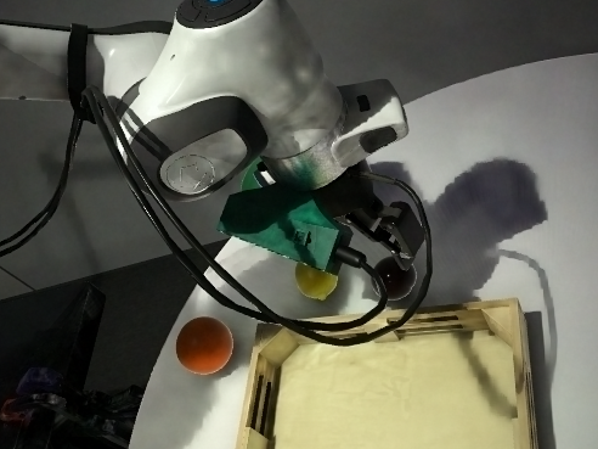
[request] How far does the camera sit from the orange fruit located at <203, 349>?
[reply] Around 29.5 in.
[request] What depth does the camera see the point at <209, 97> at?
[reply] Depth: 17.9 in.
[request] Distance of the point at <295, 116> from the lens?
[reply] I'd say 19.1 in.
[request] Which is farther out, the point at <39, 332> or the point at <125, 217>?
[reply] The point at <125, 217> lies farther out.
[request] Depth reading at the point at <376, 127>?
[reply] Somewhere near 20.4 in.
